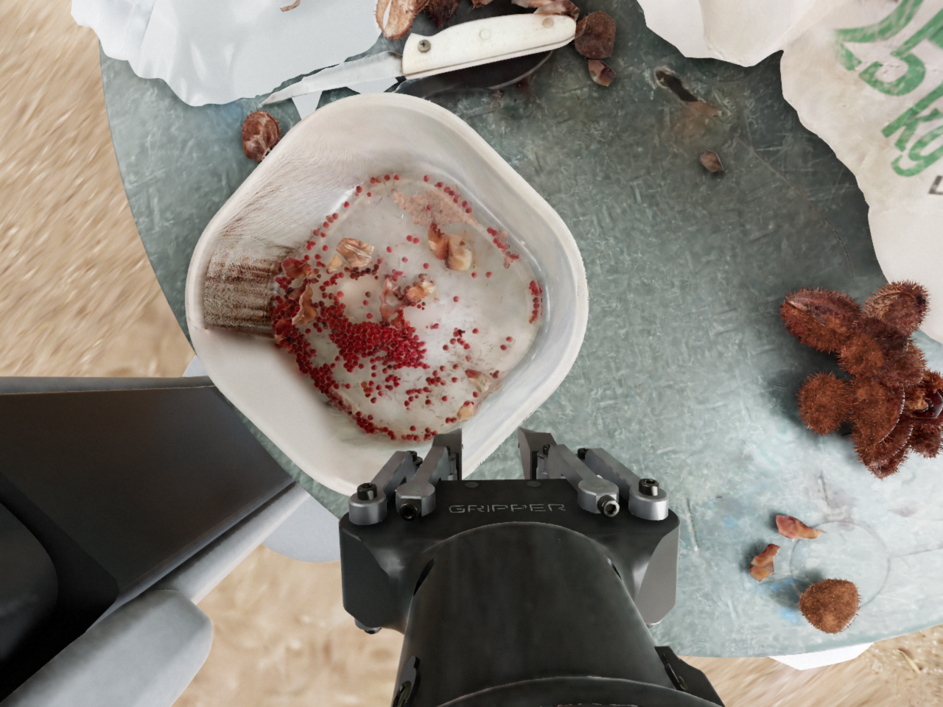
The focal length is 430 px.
how far sideways is the pod chaff at (x=310, y=311) from the tool tip
[centimeters] Leave out the unit. Count left as positive.
Answer:
+12.9
What's the lateral misalignment of the brown pod at (x=839, y=603) relative to the jaws? [centimeters] Leave out the unit. Positive means left.
Answer:
-25.1
sideways and vertical correction to aim the gripper at the white handled knife at (x=443, y=51)? [centimeters] Leave out the unit. Use signs: + is left and down.
Answer:
+2.8, -24.1
how much to move the arm left or right and up or down so it lines up with the empty husk at (x=397, y=18)
[centimeters] Leave out the unit. Use signs: + is left and down.
Answer:
+6.2, -27.2
